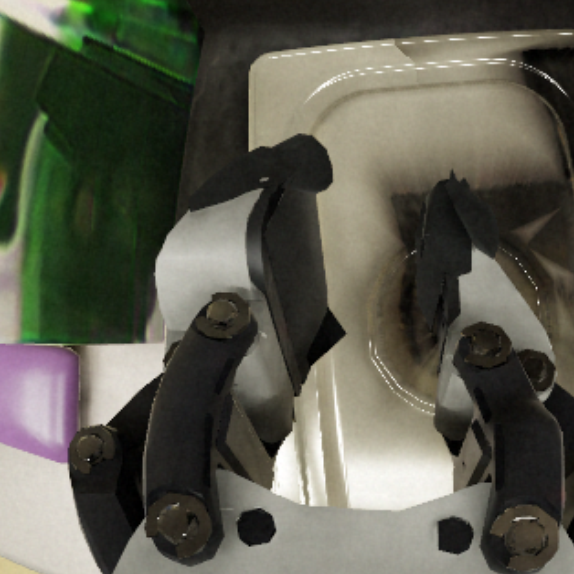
I need to know which is nearer the camera, the spot at pixel [244, 454] or the spot at pixel [264, 41]. -> the spot at pixel [244, 454]
how far away is the spot at pixel [571, 414] from the camera in this shot -> around 3 inches
How much more remote from the camera is the spot at pixel [366, 318] than the spot at pixel [176, 342]? -> around 4 inches
Is the distance from the camera to the spot at pixel [121, 6] greater than the distance to the spot at pixel [265, 249]? Reply YES or NO. -> YES
What distance separates the spot at pixel [264, 41] from the spot at pixel [265, 249]? -> around 8 inches
How far apart, point to point, are the spot at pixel [244, 454] and the spot at pixel [176, 342]? -> around 1 inch
Say how far the spot at pixel [121, 6] is from the spot at pixel [571, 414]. -> around 8 inches
